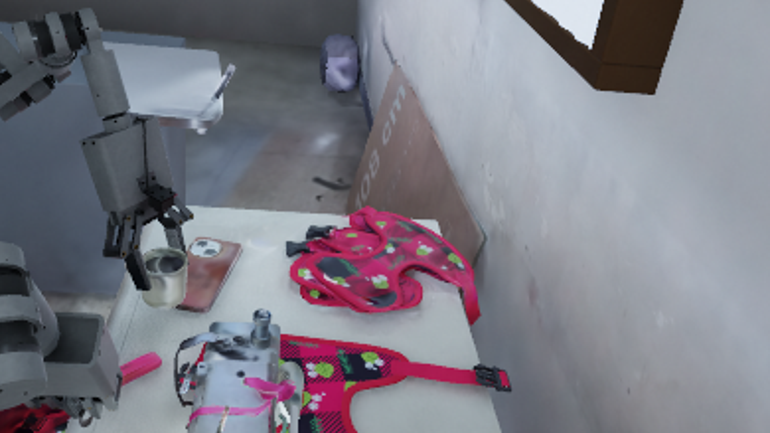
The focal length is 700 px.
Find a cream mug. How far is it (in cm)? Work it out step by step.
Pixel: (166, 283)
Edges: (164, 247), (164, 307)
Size in pixels = 307 - 247 = 60 px
Actual size: about 8.1 cm
Distance = focal length * actual size / size in pixels = 700 * 8.1 / 60 = 94.5 cm
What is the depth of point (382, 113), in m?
2.594
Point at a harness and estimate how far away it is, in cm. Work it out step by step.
Pixel: (362, 244)
Edges: (306, 236), (378, 243)
Size in pixels = sqrt((378 - 306)^2 + (243 - 236)^2) = 72 px
Actual size: about 11.9 cm
Distance = focal length * actual size / size in pixels = 700 * 11.9 / 72 = 115.7 cm
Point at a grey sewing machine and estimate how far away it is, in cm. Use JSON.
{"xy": [230, 394], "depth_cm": 55.8}
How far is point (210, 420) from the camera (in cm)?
53.3
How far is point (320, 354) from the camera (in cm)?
91.6
